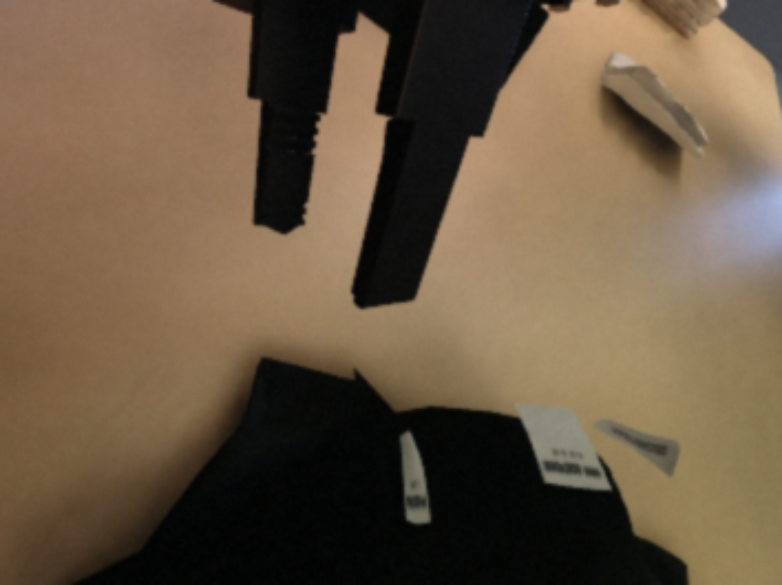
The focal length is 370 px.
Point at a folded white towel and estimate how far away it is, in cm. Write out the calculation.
Pixel: (670, 111)
Edge pixels: (607, 61), (706, 141)
Size in pixels = sqrt((706 - 607)**2 + (141 - 61)**2) = 127 px
Physical size ~ 17.4 cm
Distance = focal length * physical size / size in pixels = 370 * 17.4 / 127 = 50.7 cm
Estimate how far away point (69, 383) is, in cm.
19.4
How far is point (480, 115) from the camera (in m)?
0.071
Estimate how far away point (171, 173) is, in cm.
25.9
